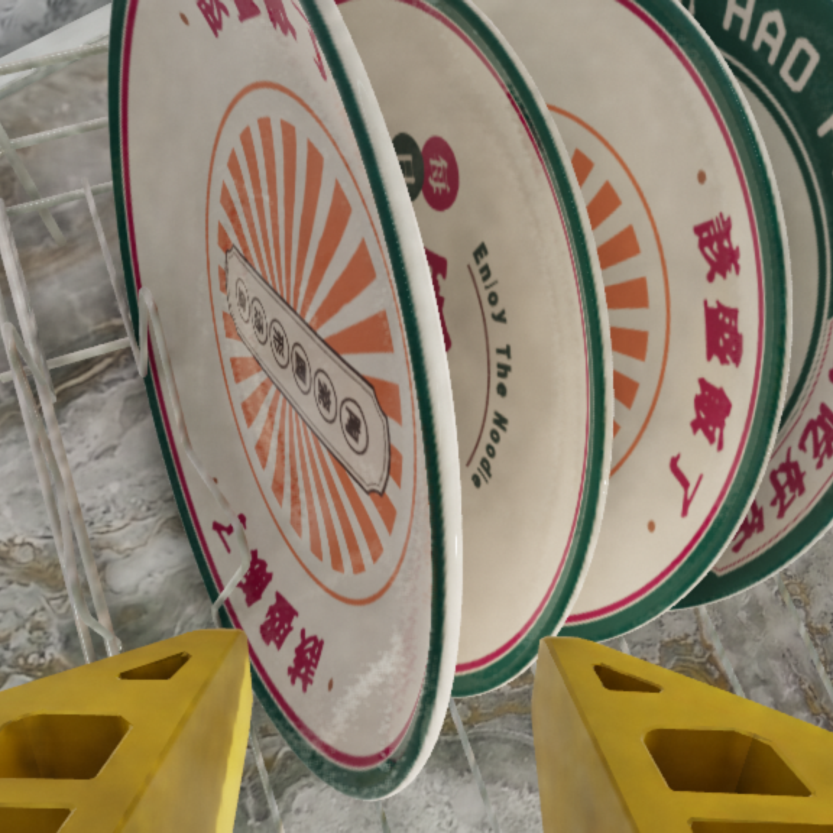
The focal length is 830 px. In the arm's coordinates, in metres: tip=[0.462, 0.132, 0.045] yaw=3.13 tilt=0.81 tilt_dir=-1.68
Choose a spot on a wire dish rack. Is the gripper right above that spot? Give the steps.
Wire dish rack: at (35, 423)
Going straight down, the gripper lands at: (358, 668)
Offset right in the image ≈ -0.086 m
Offset up in the image ≈ 0.059 m
Image right, in the arm's axes = (cos(yaw), sin(yaw)) = (cos(3.13), sin(3.13)) = (-1.000, 0.012)
Image up, in the arm's axes = (-sin(yaw), cos(yaw)) = (-0.012, -1.000)
Move = offset right · image right + offset up · image up = -0.086 · (-1.000, 0.012) + 0.059 · (-0.012, -1.000) = (0.085, -0.060) m
Goal = tip + move = (0.462, 0.132) + (0.085, -0.060) = (0.547, 0.072) m
Distance to move = √(0.085² + (-0.060)²) = 0.104 m
Lined up (within 0.02 m)? 0.104 ≥ 0.02, so no
